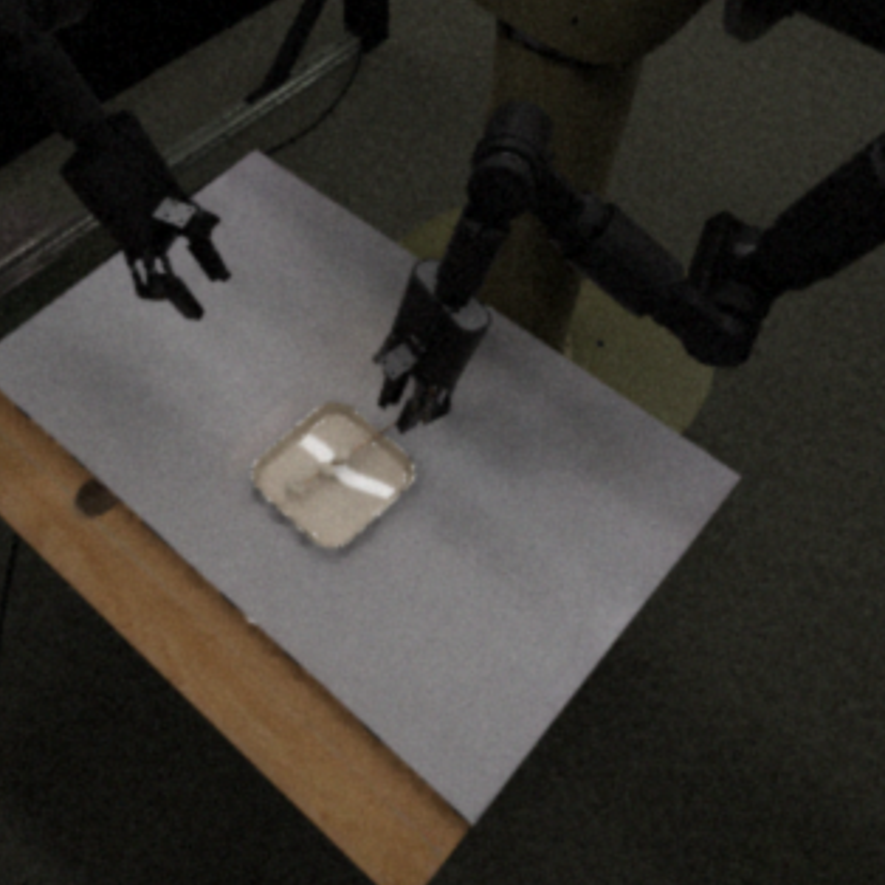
Before I do anything, I need to know how wide the square tray located at x=297, y=458 is.
A: 0.148m
B: 0.079m
A
How far is the square tray located at x=297, y=458 from where the picture was taken?
A: 1.081m
B: 1.618m
C: 0.723m
D: 2.420m
A
